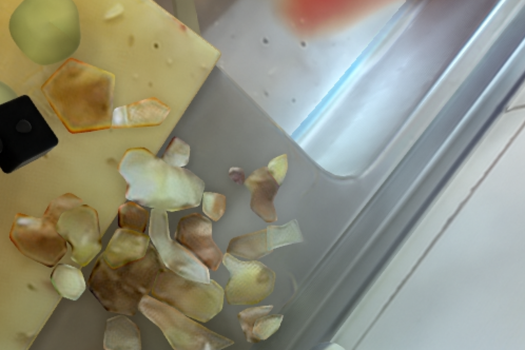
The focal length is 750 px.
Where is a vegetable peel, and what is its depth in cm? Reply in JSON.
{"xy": [261, 198], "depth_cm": 76.4}
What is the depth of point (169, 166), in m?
0.72
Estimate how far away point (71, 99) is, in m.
0.69
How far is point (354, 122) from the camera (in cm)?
97.1
